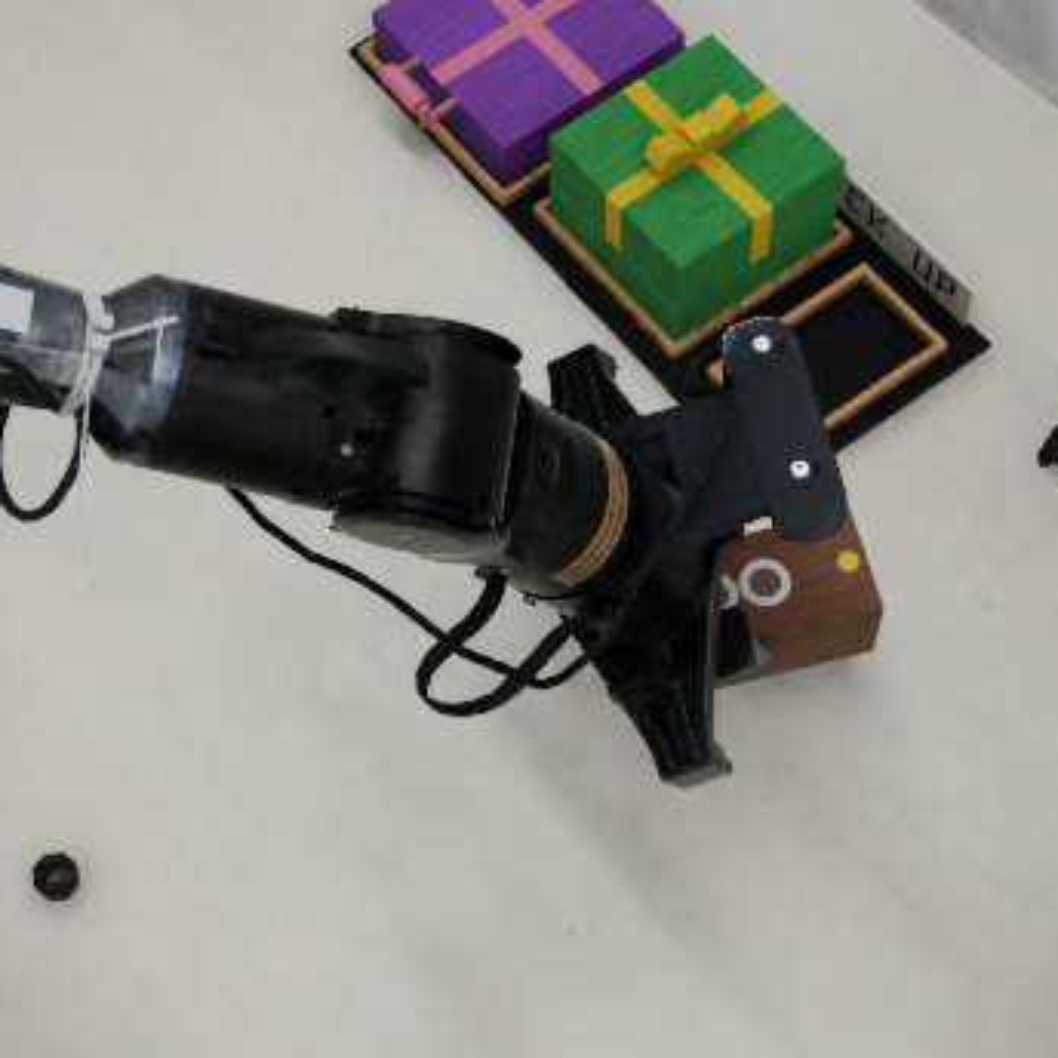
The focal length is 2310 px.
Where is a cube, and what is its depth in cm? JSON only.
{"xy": [739, 176], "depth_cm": 98.0}
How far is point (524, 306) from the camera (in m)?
1.042
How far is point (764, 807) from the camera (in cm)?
91.4
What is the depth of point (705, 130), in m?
0.976
